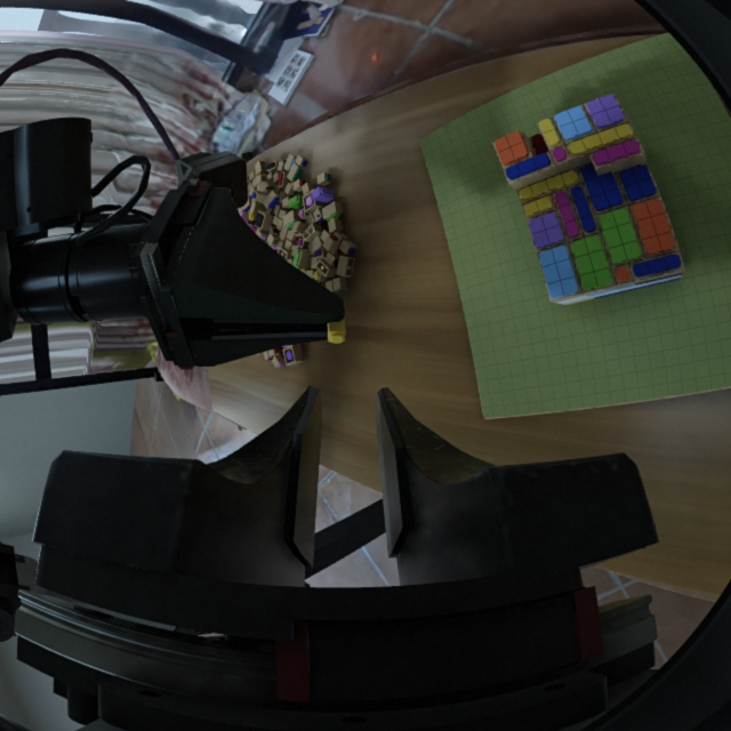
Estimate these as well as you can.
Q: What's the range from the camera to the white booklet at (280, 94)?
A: About 105.7cm.
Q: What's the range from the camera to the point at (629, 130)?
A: About 10.4cm.
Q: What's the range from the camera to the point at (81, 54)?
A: About 12.1cm.
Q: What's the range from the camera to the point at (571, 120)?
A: About 11.9cm.
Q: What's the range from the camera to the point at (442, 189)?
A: About 22.3cm.
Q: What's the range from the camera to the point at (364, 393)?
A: About 29.7cm.
